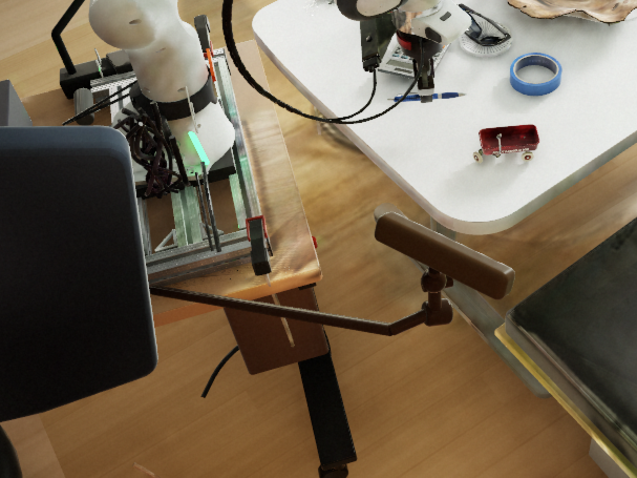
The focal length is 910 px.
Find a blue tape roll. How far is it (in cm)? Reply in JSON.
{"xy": [557, 69], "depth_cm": 166.2}
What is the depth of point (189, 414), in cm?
211.1
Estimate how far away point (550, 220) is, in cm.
239.3
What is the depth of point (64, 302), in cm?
108.7
